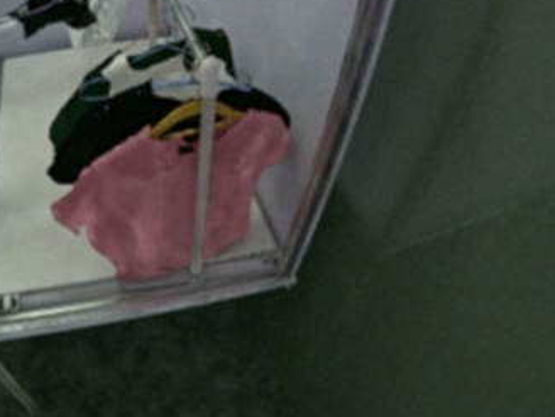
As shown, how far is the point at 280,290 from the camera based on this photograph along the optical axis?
116.2 centimetres

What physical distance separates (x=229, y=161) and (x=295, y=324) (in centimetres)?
78.5

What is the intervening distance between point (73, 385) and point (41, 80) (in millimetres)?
1156

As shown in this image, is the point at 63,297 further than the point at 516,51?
Yes

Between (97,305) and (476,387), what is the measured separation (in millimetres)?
825

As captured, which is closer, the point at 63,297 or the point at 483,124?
the point at 483,124

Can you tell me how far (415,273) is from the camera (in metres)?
0.896

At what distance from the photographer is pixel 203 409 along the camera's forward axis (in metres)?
1.537

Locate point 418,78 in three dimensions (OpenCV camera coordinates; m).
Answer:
(0.267, -0.230, 0.780)

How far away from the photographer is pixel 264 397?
1624mm

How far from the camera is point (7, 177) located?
1.098 m

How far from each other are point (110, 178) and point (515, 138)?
663 mm

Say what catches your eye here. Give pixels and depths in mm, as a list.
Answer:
- pink shirt (136, 199): 794 mm
- clothes rack (210, 77): 654 mm
- white plastic basket (85, 38): 1148 mm

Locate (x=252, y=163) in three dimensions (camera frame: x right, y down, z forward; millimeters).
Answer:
(-49, -91, 919)

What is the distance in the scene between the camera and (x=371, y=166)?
3.185 ft

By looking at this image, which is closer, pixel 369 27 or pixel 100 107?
pixel 369 27

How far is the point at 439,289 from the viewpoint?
0.836m

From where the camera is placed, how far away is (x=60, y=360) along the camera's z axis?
59.40 inches
